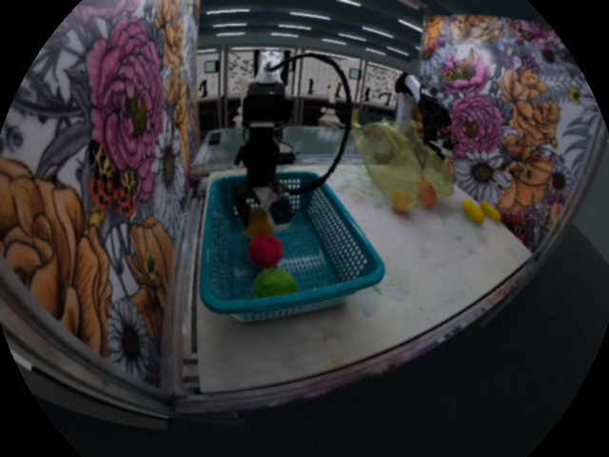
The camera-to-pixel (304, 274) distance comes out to 414 mm.
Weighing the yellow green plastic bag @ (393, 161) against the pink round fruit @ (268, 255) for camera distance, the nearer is the pink round fruit.
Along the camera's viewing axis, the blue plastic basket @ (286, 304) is 248 mm out.
